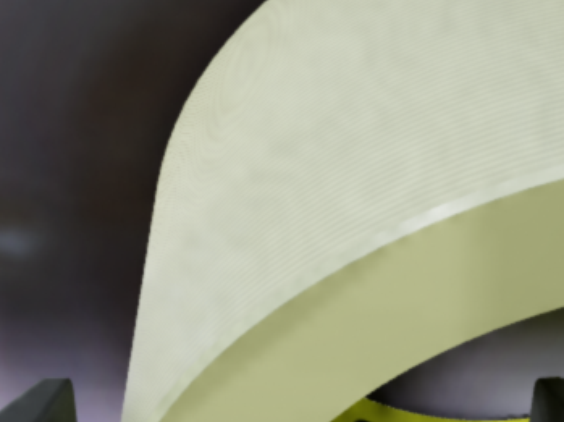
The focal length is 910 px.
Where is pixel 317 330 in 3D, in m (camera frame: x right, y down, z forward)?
(0.002, 0.008, 0.066)

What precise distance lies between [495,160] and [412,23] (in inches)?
0.86

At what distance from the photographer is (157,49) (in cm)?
10.6

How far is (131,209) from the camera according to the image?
122 millimetres

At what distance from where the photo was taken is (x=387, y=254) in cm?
6.1

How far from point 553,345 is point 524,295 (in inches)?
3.18

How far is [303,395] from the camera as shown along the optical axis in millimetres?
70

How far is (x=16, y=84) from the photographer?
109 millimetres

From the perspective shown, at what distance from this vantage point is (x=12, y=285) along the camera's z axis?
0.130 m

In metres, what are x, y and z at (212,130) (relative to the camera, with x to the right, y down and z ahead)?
(-0.007, -0.008, 0.092)

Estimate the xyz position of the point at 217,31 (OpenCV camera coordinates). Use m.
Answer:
(-0.008, -0.021, 0.105)

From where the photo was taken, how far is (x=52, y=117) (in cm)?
11.2

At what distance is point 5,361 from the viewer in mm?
140

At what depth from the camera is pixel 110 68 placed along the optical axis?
0.108m
